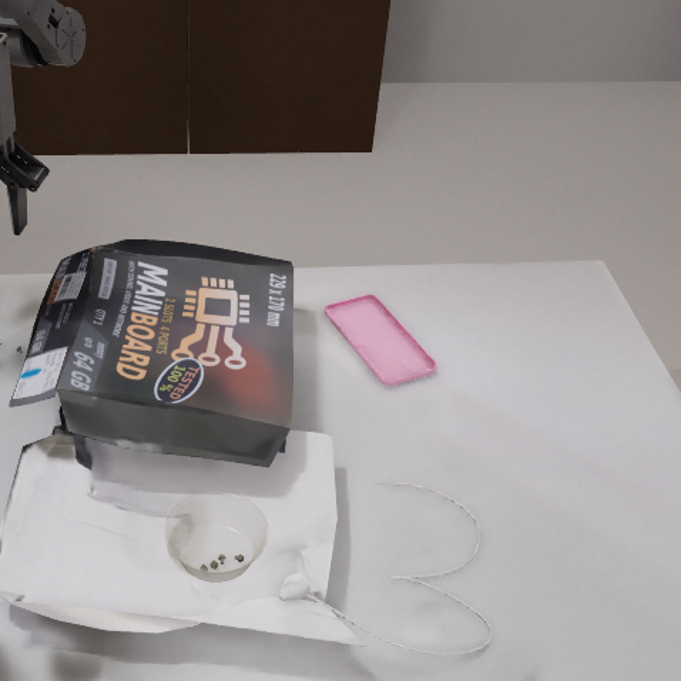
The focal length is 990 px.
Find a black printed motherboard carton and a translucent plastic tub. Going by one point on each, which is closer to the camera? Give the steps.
Black printed motherboard carton: pixel (168, 345), depth ≈ 106.6 cm
Translucent plastic tub: pixel (237, 517), depth ≈ 95.2 cm
Compare the depths: 95.2 < 106.6
Closer to the camera: translucent plastic tub
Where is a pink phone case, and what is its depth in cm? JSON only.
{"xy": [368, 319], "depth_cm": 129.0}
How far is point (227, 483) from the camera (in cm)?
100.1
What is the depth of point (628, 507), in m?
1.048
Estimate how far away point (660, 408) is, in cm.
117.0
